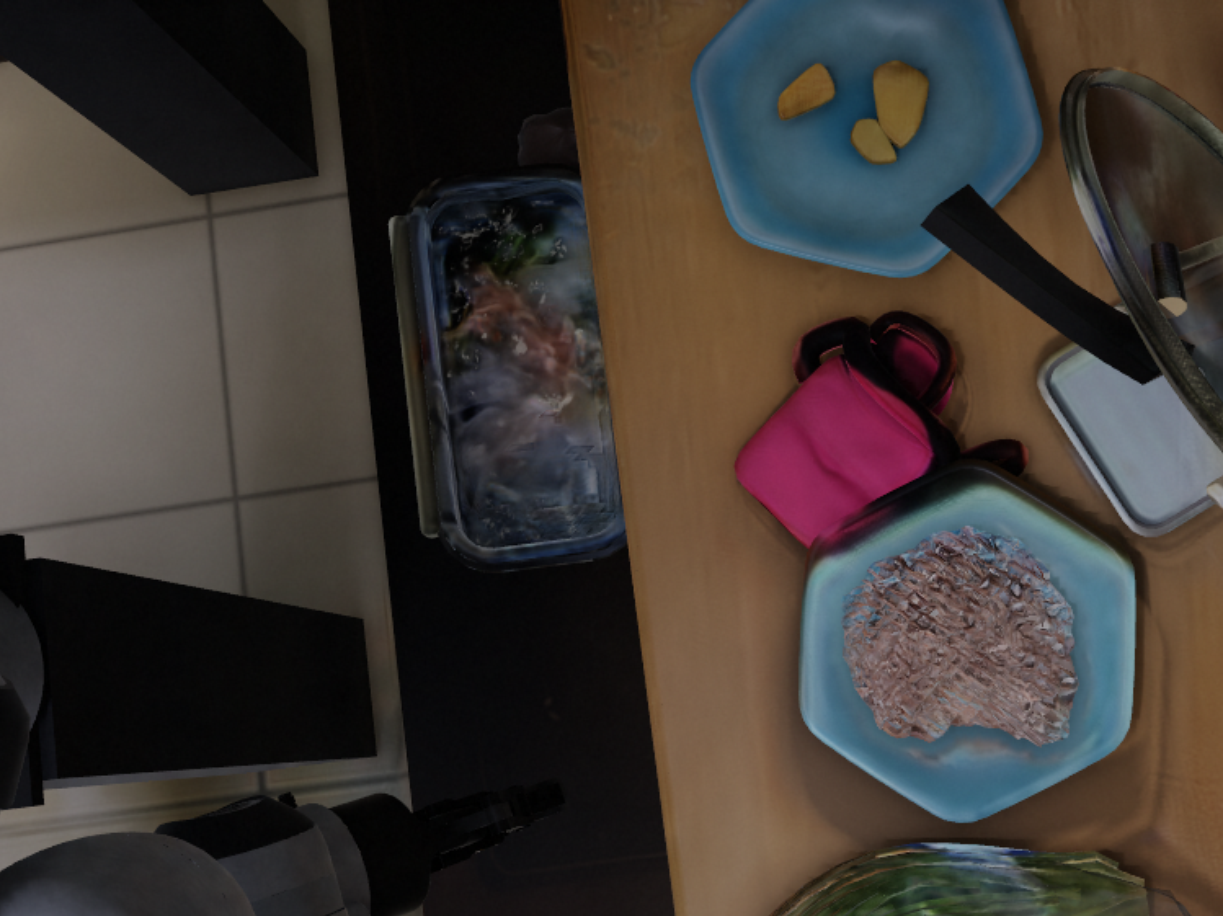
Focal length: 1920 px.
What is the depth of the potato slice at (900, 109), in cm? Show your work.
Actual size ≈ 5.6 cm
Edges: (900, 60), (900, 148)
Apparent size = 148 - 60 = 88 px
Depth = focal length · actual size / apparent size = 1920 · 5.6 / 88 = 122.2 cm
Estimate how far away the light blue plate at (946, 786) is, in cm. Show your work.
Actual size ≈ 21.3 cm
Edges: (966, 459), (966, 822)
Apparent size = 822 - 459 = 363 px
Depth = focal length · actual size / apparent size = 1920 · 21.3 / 363 = 112.7 cm
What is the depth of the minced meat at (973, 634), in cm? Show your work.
Actual size ≈ 13.5 cm
Edges: (844, 629), (1074, 639)
Apparent size = √((1074 - 844)² + (639 - 629)²) = 230 px
Depth = focal length · actual size / apparent size = 1920 · 13.5 / 230 = 112.7 cm
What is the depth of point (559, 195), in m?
1.33
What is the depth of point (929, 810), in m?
1.12
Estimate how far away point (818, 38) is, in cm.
120.1
